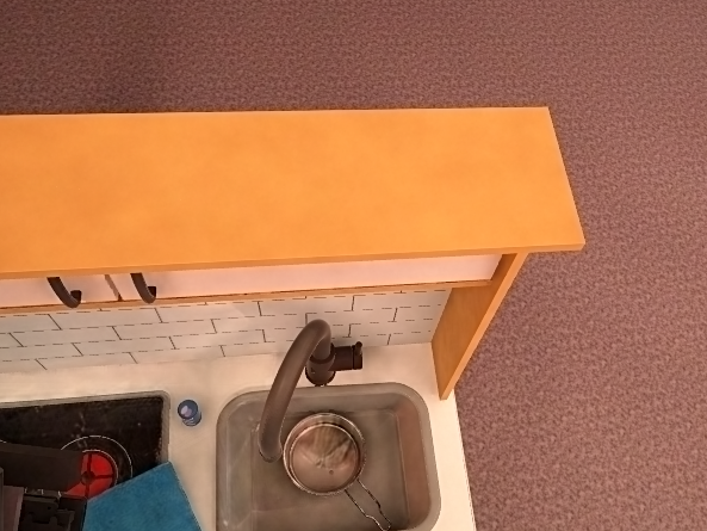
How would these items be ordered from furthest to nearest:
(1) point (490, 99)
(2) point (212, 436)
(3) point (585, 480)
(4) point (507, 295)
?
(1) point (490, 99)
(4) point (507, 295)
(3) point (585, 480)
(2) point (212, 436)

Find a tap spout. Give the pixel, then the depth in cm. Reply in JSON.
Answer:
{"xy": [271, 417], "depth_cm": 63.7}

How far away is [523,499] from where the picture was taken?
1.394 meters

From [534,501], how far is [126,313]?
1009 millimetres

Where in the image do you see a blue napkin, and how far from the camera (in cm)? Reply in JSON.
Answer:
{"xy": [123, 529], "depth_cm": 73.1}

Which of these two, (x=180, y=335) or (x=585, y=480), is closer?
(x=180, y=335)

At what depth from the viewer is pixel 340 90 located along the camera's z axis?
6.202 feet

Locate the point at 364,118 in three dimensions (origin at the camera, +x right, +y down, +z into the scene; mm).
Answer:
(8, -99, 469)

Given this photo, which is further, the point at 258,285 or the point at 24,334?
the point at 24,334

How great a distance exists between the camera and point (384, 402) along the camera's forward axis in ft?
2.807

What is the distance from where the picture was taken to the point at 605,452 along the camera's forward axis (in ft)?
4.748

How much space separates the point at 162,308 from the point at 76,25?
1523 mm

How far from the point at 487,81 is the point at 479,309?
1.457 metres

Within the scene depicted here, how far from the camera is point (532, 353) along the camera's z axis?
1549mm

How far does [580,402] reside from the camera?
4.916 feet

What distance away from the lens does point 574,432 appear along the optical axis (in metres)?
1.466

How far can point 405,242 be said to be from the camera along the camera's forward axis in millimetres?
424

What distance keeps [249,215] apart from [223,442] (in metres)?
0.432

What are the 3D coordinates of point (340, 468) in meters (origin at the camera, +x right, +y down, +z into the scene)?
(-0.015, 0.247, 0.843)

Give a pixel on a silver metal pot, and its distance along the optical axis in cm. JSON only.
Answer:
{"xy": [330, 437], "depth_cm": 86.1}
